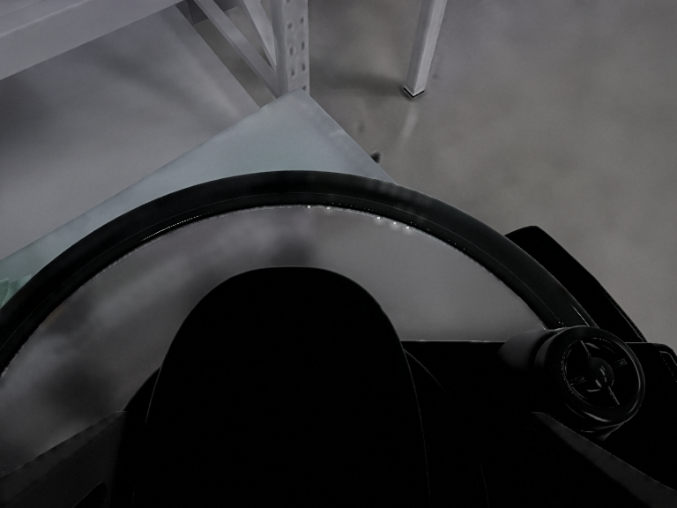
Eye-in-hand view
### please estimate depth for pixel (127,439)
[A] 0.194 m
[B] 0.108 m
B

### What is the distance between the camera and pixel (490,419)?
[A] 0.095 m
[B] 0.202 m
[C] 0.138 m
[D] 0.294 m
C

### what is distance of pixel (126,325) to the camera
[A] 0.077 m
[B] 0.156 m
B

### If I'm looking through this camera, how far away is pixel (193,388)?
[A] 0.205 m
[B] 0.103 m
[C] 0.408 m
B

